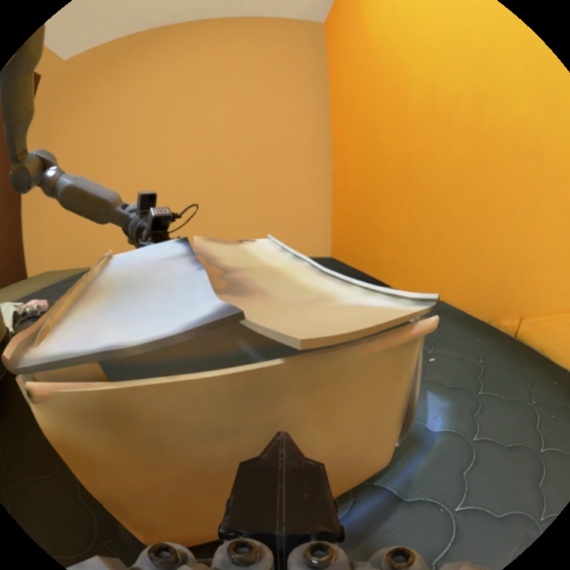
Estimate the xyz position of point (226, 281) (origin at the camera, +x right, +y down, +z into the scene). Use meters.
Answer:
(-0.050, -0.003, 0.209)

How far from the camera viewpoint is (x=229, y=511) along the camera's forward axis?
0.036 m

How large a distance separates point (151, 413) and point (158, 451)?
0.021 meters

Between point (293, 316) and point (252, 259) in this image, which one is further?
point (252, 259)

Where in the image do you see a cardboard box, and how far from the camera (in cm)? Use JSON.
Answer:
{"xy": [132, 400], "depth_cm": 6.9}

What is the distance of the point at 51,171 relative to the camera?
349mm

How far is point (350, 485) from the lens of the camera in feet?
0.475

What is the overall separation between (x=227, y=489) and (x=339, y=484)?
90 millimetres

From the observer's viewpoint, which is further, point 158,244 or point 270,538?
point 158,244

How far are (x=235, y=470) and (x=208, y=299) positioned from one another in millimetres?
92

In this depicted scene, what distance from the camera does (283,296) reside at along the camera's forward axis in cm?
19.0

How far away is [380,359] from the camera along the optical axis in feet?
0.399

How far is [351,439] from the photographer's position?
0.123 metres

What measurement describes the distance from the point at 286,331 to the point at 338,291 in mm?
123

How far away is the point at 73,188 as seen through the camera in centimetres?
38.1

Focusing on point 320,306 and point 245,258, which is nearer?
point 320,306

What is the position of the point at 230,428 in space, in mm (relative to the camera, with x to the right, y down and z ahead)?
(-22, 59, 87)

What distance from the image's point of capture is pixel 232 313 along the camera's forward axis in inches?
3.74
